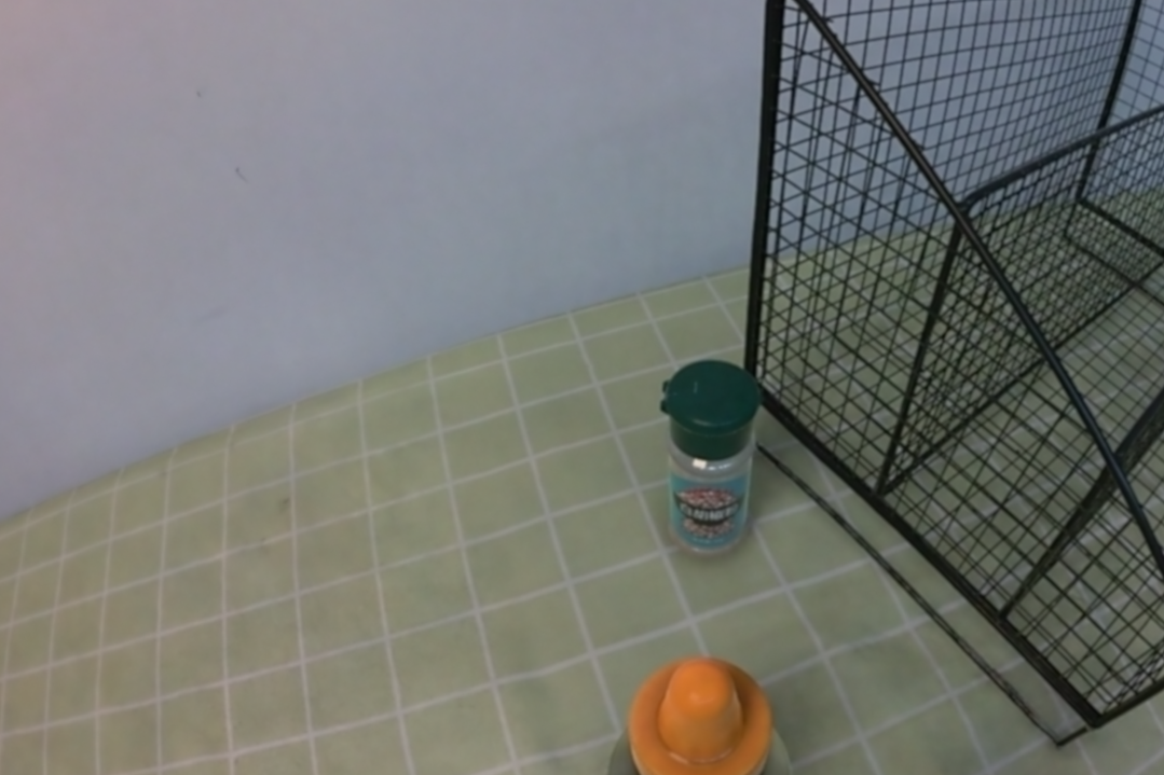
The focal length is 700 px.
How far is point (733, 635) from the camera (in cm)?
30.8
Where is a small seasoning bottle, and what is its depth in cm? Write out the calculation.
Pixel: (719, 502)
Edges: (670, 491), (748, 493)
Span in pixels = √((748 − 670)² + (493 − 491)²) = 78 px
Actual span ≈ 3.4 cm
Distance from the camera = focal length × actual span ÷ span in pixels = 700 × 3.4 ÷ 78 = 30.5 cm
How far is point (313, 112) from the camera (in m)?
0.281
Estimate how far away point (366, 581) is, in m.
0.329
